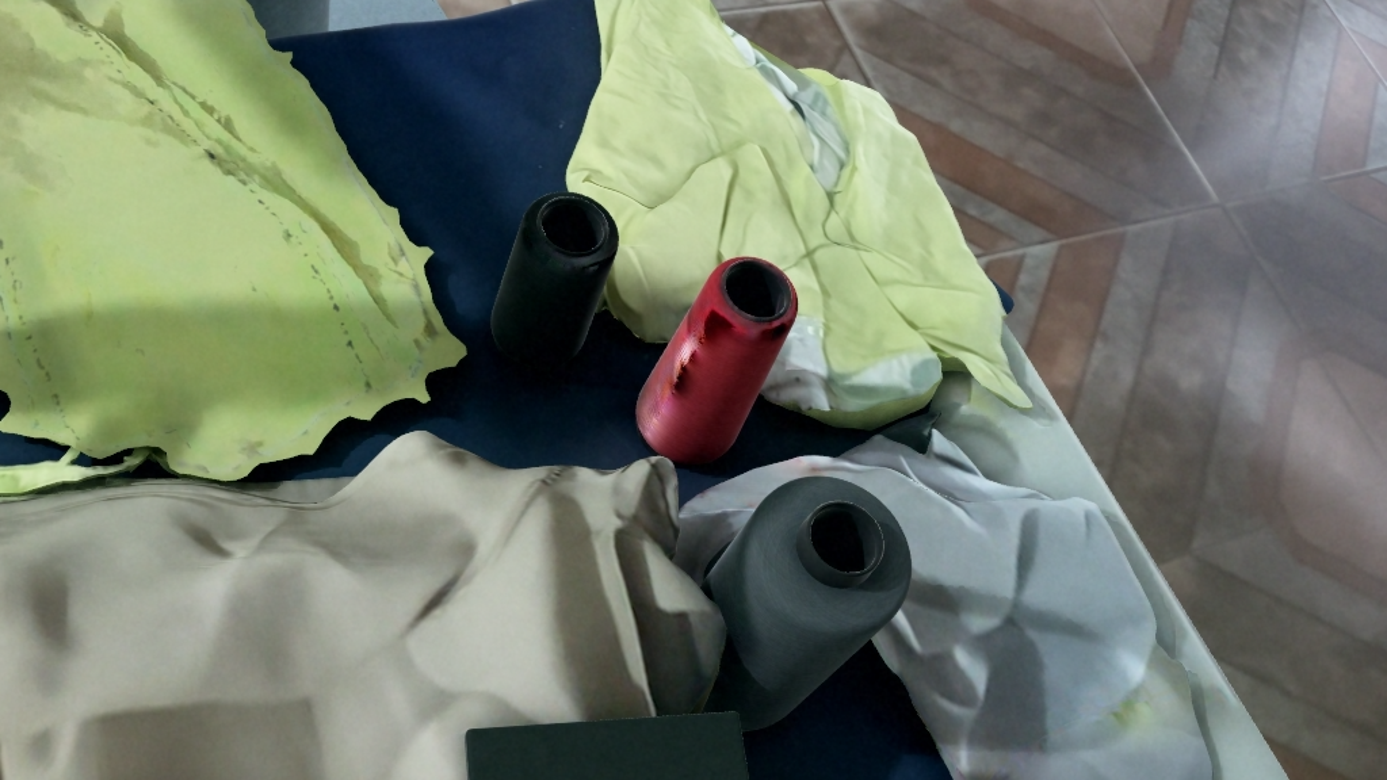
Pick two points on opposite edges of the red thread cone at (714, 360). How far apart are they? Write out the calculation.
True span ~ 5.0 cm
Edges: (671, 339), (762, 384)
Span in the image = sqrt((762 - 671)**2 + (384 - 339)**2) = 102 px
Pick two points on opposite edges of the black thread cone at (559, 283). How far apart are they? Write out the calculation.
True span ~ 4.8 cm
Edges: (506, 266), (599, 297)
Span in the image = sqrt((599 - 506)**2 + (297 - 266)**2) = 98 px
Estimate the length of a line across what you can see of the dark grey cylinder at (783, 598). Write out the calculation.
True span ~ 6.9 cm
Edges: (730, 545), (845, 660)
Span in the image = sqrt((845 - 730)**2 + (660 - 545)**2) = 163 px
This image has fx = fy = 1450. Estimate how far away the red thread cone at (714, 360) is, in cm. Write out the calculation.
Distance = focal length * true span / span in the image = 1450 * 5.0 / 102 = 71.1 cm
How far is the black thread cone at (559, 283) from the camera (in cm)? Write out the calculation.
Distance = focal length * true span / span in the image = 1450 * 4.8 / 98 = 71.0 cm
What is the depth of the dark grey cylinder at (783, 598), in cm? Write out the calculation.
Distance = focal length * true span / span in the image = 1450 * 6.9 / 163 = 61.4 cm
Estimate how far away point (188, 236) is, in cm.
74.2
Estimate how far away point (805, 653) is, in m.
0.605
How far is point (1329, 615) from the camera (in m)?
1.789
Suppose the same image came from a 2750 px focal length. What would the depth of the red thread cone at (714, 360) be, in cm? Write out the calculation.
Distance = focal length * true span / span in the image = 2750 * 5.0 / 102 = 134.8 cm
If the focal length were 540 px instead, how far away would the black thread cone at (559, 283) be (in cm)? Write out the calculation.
Distance = focal length * true span / span in the image = 540 * 4.8 / 98 = 26.4 cm
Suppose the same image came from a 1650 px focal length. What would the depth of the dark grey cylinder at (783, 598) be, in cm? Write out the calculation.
Distance = focal length * true span / span in the image = 1650 * 6.9 / 163 = 69.8 cm
